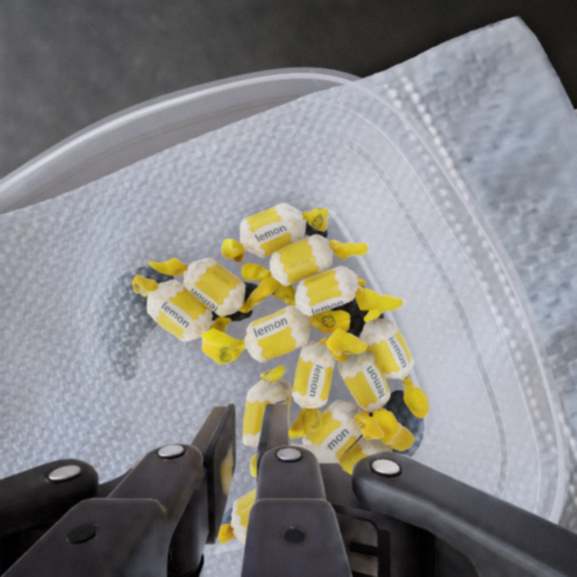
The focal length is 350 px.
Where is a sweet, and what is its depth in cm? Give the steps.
Pixel: (322, 286)
Opposite edges: (335, 267), (337, 306)
Apparent size = sqrt((337 - 335)^2 + (306 - 267)^2) = 39 px
Real size ≈ 1.6 cm
Distance = focal length * real size / apparent size = 350 * 1.6 / 39 = 14.4 cm
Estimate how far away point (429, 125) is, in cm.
15.5
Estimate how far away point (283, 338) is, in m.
0.137
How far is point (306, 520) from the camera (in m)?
0.044
